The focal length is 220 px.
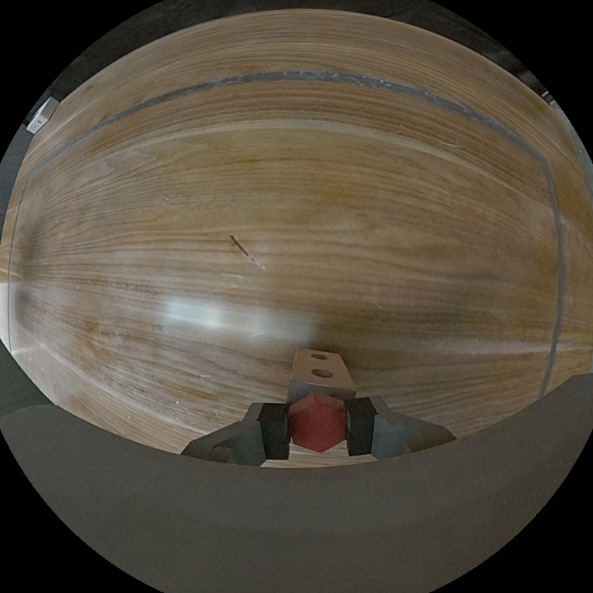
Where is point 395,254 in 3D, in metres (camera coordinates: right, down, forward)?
(0.074, -0.031, 0.154)

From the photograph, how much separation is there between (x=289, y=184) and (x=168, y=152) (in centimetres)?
13.3

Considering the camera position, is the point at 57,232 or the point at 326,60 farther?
the point at 57,232

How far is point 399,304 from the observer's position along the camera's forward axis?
0.155 m

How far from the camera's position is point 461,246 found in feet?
0.492

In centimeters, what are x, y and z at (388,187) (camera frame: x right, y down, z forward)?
(7.3, -8.7, 15.3)

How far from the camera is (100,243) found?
17.2 centimetres

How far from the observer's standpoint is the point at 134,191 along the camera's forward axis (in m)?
0.167

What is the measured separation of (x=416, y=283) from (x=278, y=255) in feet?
0.350

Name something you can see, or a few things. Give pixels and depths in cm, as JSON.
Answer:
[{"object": "red screw", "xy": [318, 419], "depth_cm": 7.6}, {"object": "wooden block", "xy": [318, 370], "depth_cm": 11.0}]

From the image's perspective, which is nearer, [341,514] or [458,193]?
[341,514]

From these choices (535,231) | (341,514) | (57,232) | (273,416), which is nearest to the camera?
(341,514)

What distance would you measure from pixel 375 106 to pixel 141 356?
32.6 cm

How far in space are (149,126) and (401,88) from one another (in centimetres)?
28.4

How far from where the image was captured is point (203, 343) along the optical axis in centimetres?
16.6

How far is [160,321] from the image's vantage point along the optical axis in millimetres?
168

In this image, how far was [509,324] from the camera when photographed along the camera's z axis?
14.7 cm

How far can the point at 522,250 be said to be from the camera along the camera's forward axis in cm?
14.4
